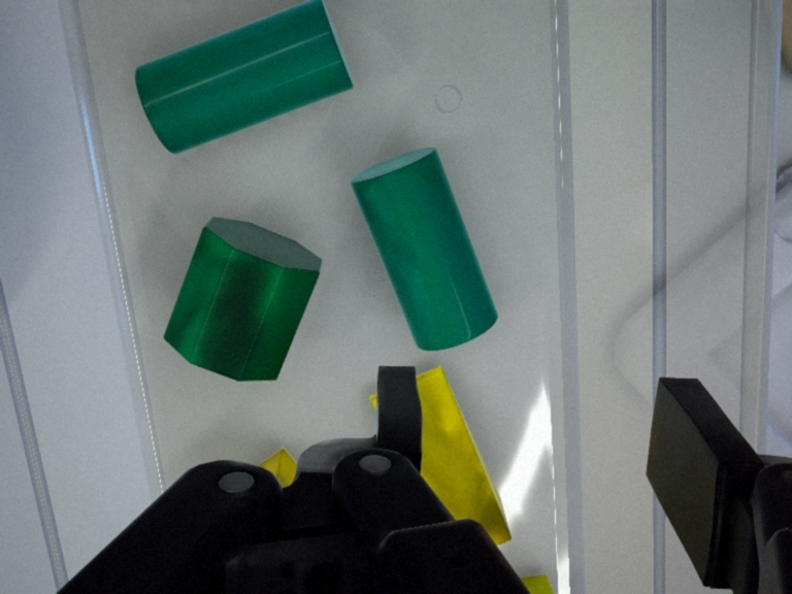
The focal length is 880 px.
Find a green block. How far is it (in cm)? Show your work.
Position in the image: (302, 34)
Endpoints: (145, 114), (339, 41)
Size in the image = sqrt((339 - 145)^2 + (114 - 41)^2) = 207 px
Physical size: about 6.2 cm
Distance from the camera = focal length * physical size / size in the image = 880 * 6.2 / 207 = 26.4 cm
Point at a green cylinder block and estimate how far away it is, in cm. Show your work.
Position in the image: (441, 281)
Endpoints: (390, 158), (464, 343)
Size in the image = sqrt((464 - 390)^2 + (343 - 158)^2) = 199 px
Physical size: about 6.3 cm
Distance from the camera = focal length * physical size / size in the image = 880 * 6.3 / 199 = 27.9 cm
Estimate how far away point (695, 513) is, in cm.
14.4
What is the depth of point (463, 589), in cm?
9.0
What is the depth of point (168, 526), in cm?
10.5
